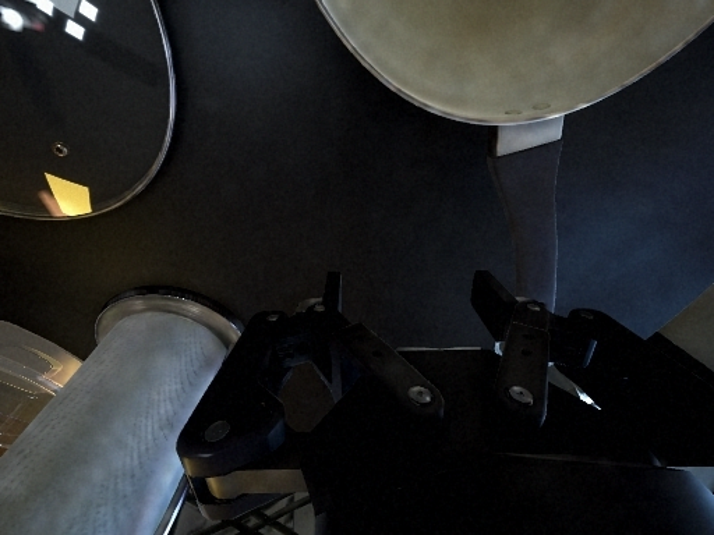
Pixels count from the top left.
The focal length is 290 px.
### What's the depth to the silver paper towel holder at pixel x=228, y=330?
Roughly 34.1 cm from the viewpoint.

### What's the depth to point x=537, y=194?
Roughly 21.2 cm from the viewpoint.

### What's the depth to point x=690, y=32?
Roughly 16.1 cm from the viewpoint.

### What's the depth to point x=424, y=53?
Roughly 21.0 cm from the viewpoint.

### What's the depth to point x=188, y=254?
Roughly 29.6 cm from the viewpoint.

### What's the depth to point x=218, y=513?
Roughly 7.3 cm from the viewpoint.

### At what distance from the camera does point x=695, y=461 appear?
7.1 cm, roughly.

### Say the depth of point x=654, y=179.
Somewhere near 28.6 cm.

